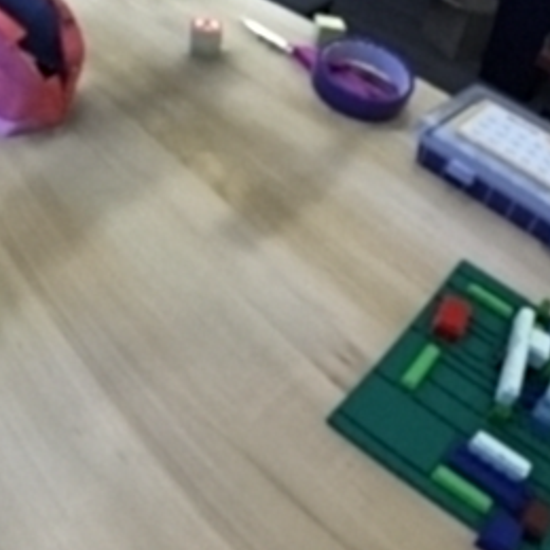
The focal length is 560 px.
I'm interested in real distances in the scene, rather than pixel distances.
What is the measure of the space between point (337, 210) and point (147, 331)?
15.9 centimetres

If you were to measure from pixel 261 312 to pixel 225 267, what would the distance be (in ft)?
0.116

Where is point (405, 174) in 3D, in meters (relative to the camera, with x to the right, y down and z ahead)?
(0.100, -0.073, 0.416)

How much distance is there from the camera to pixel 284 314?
298mm

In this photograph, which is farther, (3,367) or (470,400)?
(470,400)

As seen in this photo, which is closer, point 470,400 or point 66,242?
point 470,400

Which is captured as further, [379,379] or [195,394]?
[379,379]

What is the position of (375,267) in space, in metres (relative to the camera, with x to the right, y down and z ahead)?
(0.061, -0.003, 0.337)

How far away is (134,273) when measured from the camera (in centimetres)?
29.3

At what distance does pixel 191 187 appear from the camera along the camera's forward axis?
35.4 centimetres

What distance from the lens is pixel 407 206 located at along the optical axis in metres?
0.388

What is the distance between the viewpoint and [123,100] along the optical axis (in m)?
0.411

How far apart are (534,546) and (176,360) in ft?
0.629

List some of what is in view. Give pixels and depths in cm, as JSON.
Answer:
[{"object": "clear plastic box", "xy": [477, 157], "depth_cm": 38.2}, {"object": "toy", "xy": [548, 405], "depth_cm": 26.8}, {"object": "tape roll", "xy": [326, 85], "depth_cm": 44.8}]

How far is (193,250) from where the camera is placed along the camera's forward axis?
316 millimetres

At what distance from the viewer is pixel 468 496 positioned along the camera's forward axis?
0.233 m

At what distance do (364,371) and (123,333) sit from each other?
12.0 cm

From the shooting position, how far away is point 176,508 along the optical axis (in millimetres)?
213
